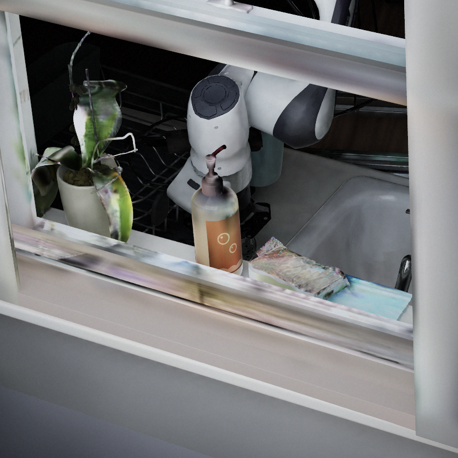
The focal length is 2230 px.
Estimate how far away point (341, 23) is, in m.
3.14
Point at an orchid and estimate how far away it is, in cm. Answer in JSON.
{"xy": [86, 177], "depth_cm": 297.5}
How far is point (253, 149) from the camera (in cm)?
329.2
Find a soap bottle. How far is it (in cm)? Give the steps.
Position in the image: (208, 232)
Edges: (193, 233), (240, 229)
Apparent size = sqrt((240 - 193)^2 + (233 - 229)^2) = 47 px
Physical size ≈ 6.1 cm
Distance from the camera = focal length * physical size / apparent size = 2230 * 6.1 / 47 = 289.4 cm
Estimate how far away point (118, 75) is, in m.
3.70
